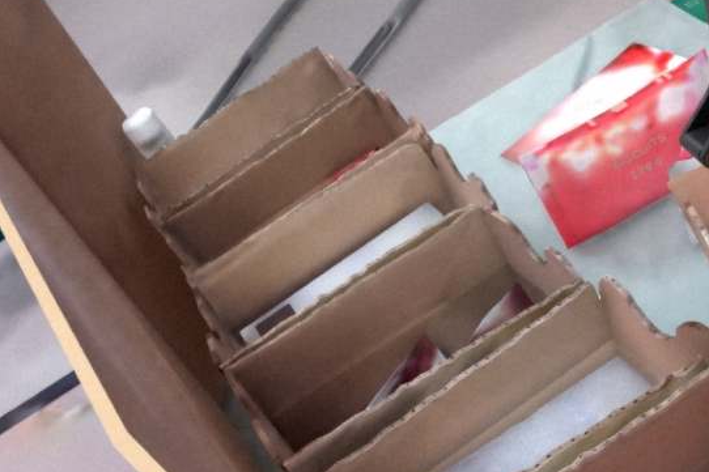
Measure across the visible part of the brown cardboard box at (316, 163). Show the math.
True size ≈ 22.9 cm
Endpoints: (162, 230), (418, 120)
Apparent size = √((418 − 162)² + (230 − 120)²) = 279 px
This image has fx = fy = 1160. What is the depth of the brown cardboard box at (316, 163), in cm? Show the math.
Depth = focal length × true size ÷ apparent size = 1160 × 22.9 ÷ 279 = 95.2 cm
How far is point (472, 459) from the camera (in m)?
0.682
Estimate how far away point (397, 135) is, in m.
0.971
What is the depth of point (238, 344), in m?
0.899
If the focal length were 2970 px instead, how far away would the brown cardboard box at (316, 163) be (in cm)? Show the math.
Depth = focal length × true size ÷ apparent size = 2970 × 22.9 ÷ 279 = 243.8 cm
